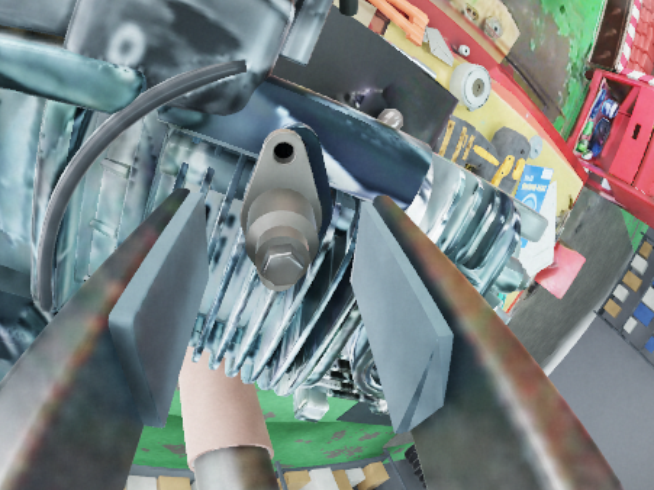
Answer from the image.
Am I right that pixel (213, 419) is closer to the camera than the thick grey ring located at (477, 77), or not? (yes/no)
Answer:
no
Report the depth value at the cam chain tensioner located at (290, 241). [centimetres]
Answer:
6.7
Guess how far pixel (174, 74) is from the lens. [centimetres]
Answer:
7.3
From the camera, how far is pixel (493, 338) in centimetres?
Answer:
3.5
Camera-to-pixel (3, 276) range in centimetres?
Answer:
9.4
Pixel (232, 453) vs pixel (329, 152): is the first one nearer the camera? (yes/no)
Answer:
no
